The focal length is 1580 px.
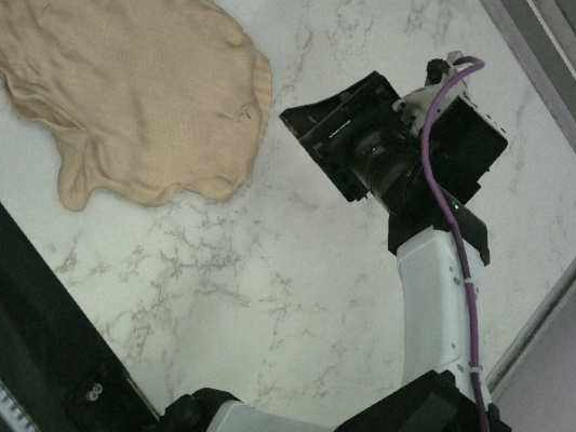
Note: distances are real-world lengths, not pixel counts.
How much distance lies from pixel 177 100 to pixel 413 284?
0.420m

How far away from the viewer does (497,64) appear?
1.947m

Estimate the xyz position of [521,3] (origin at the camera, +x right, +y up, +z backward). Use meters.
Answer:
(0.070, 0.064, -0.474)

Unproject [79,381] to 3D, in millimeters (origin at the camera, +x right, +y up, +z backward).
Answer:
(-198, -158, -1497)

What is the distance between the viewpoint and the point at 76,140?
1.532 metres

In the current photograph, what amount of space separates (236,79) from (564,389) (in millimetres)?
535

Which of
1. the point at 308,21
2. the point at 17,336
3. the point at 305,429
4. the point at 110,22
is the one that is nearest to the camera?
the point at 305,429

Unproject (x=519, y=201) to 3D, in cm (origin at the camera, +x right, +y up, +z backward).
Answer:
(28.2, 1.8, -192.8)

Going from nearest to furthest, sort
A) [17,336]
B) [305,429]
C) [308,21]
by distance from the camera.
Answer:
1. [305,429]
2. [17,336]
3. [308,21]

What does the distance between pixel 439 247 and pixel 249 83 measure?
443mm

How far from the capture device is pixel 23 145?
4.949 feet

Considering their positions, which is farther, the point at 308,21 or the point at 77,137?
the point at 308,21

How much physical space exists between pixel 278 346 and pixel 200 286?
0.113 metres

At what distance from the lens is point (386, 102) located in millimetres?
1481

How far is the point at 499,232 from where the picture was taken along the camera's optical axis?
189.7 centimetres

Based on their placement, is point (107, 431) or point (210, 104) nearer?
point (107, 431)

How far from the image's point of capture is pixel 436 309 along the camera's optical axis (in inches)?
49.96

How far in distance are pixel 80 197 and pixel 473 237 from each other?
405mm

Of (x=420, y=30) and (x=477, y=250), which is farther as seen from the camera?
(x=420, y=30)

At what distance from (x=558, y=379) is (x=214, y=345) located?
472 millimetres

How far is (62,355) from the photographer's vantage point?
1.490 metres

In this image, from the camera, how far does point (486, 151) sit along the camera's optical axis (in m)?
1.397

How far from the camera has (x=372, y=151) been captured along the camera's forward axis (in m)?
1.460
